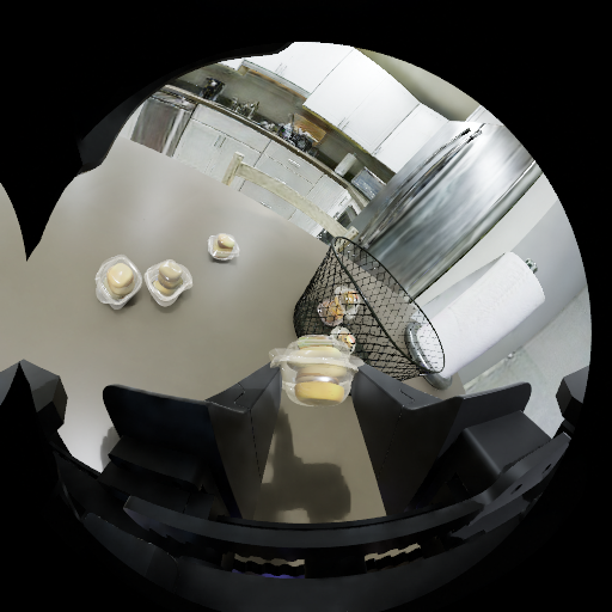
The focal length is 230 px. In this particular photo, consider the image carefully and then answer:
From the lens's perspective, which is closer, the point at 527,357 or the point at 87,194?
the point at 87,194

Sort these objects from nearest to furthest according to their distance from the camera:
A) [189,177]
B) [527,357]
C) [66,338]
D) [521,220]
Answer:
[66,338]
[189,177]
[521,220]
[527,357]

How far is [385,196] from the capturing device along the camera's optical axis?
3.794ft

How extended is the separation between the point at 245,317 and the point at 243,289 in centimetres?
4.2

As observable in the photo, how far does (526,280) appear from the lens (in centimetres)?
28.9

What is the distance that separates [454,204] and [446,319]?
1.780 ft

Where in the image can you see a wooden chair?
(236, 160)

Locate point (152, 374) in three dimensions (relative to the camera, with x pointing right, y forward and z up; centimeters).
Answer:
(-11.8, 14.7, -5.3)

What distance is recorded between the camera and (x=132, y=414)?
3.5 centimetres

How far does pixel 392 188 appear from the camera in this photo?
3.704 feet

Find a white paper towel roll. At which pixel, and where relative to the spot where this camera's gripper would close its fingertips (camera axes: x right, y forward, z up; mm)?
(473, 307), offset (321, 260, 28)

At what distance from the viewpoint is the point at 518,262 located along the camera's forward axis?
11.95 inches

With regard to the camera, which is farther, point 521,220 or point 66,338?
point 521,220

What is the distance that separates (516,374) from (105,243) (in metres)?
1.459

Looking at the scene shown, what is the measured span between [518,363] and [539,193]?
82.5 cm

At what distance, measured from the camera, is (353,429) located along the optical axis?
0.234 meters

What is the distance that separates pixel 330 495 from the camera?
16.3cm

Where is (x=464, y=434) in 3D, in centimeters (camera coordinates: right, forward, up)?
(3.4, 3.7, -2.8)

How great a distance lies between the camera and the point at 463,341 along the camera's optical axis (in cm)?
38.2

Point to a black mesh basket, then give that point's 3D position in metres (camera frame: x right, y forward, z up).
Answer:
(362, 354), at (0.085, 0.337, -0.073)
